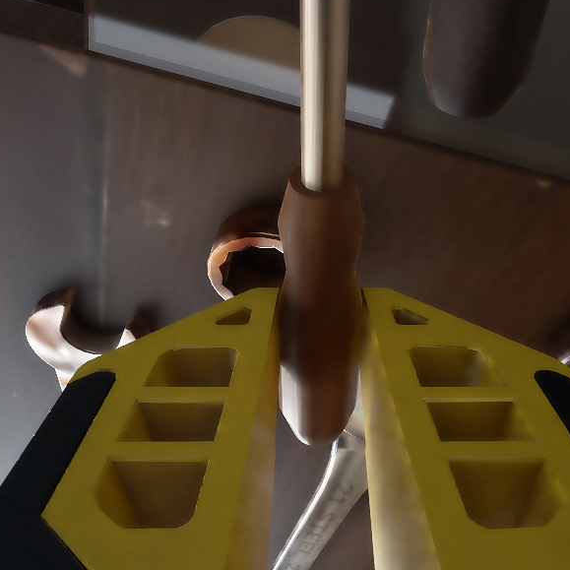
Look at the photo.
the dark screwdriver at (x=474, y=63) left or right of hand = right
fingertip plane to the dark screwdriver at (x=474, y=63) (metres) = 0.022
